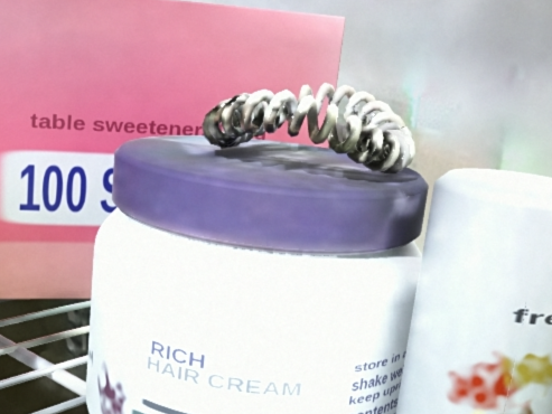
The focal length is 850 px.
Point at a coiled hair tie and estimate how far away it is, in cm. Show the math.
Pixel: (260, 113)
Edge pixels: (216, 106), (412, 137)
Span in the image = √((412 - 216)² + (137 - 106)²) = 198 px
Actual span ≈ 5.8 cm
Depth = focal length · actual span / span in the image = 850 · 5.8 / 198 = 24.9 cm
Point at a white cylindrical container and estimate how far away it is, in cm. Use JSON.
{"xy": [486, 374], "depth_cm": 21.0}
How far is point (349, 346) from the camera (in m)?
0.229
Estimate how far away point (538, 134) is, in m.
0.450
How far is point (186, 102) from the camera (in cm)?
37.0
